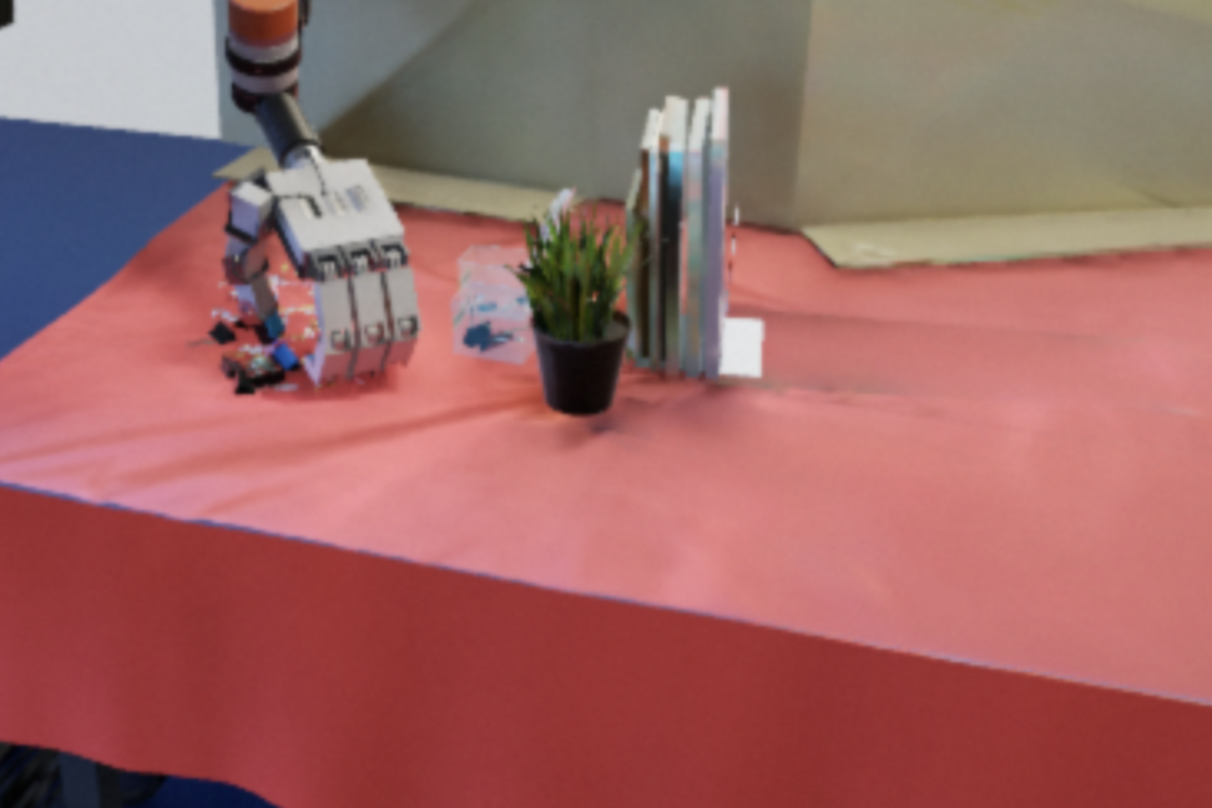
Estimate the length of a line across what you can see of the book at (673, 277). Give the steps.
Actual size: about 26.2 cm
Opposite edges: (671, 373), (678, 102)
Size in pixels = sqrt((678 - 671)^2 + (373 - 102)^2) = 271 px
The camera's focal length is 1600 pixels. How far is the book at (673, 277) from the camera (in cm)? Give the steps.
Distance = focal length * actual size / size in pixels = 1600 * 26.2 / 271 = 154.7 cm
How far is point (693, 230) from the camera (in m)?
1.45
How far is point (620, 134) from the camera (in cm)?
191.6
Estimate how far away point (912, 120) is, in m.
1.84
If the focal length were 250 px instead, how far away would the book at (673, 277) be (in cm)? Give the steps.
Distance = focal length * actual size / size in pixels = 250 * 26.2 / 271 = 24.2 cm
